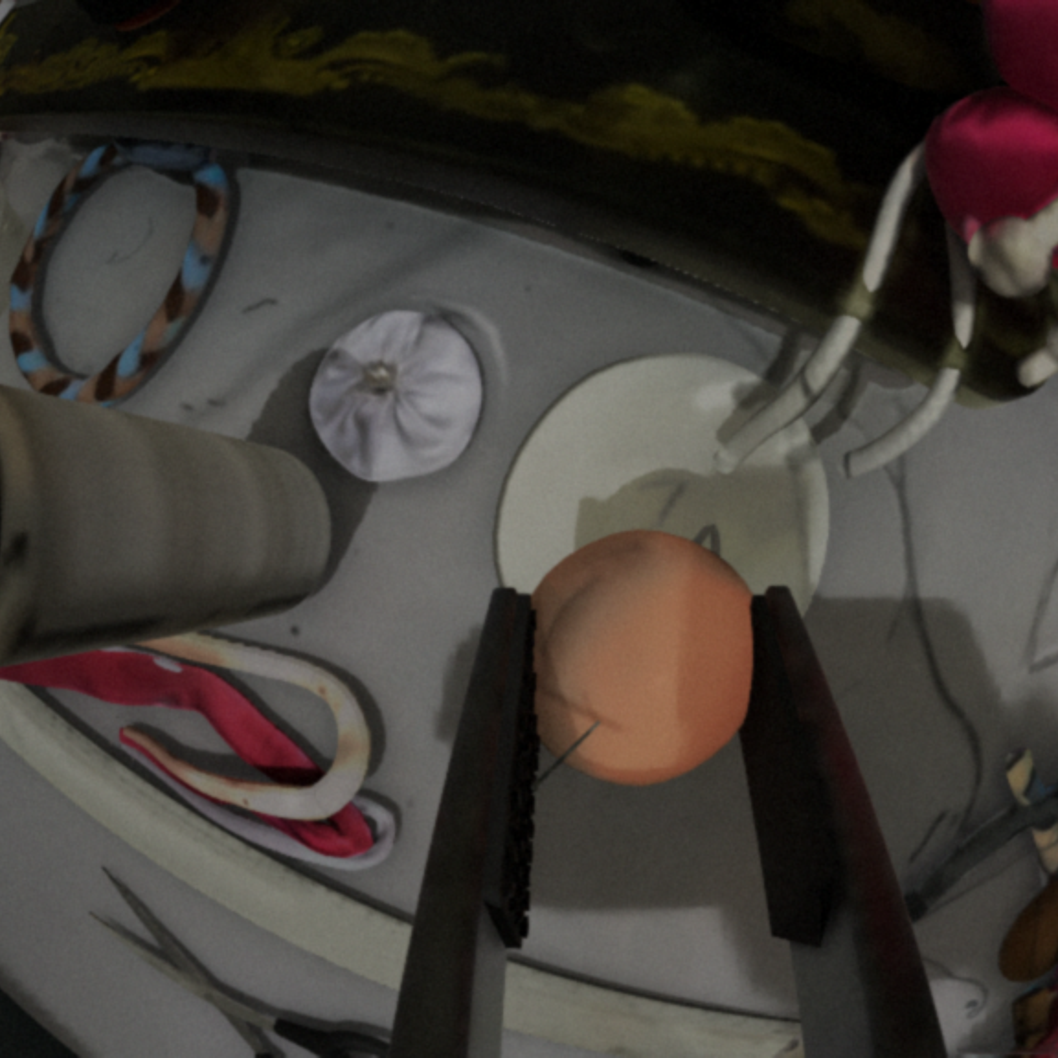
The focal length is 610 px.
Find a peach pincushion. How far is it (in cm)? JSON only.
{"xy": [605, 687], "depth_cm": 9.0}
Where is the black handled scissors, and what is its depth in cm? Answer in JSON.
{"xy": [188, 974], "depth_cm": 15.5}
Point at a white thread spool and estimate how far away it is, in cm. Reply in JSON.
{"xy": [63, 522], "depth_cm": 6.1}
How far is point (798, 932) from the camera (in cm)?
6.4
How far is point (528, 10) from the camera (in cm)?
9.2
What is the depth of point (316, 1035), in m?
0.152
